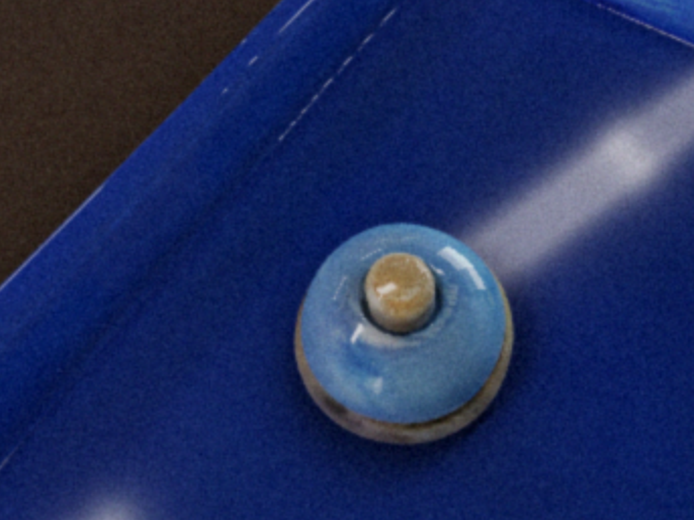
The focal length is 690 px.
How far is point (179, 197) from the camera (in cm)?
23.4
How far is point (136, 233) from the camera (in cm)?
22.4
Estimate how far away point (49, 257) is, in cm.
21.0
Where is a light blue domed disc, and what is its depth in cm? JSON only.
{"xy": [369, 328], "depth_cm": 18.5}
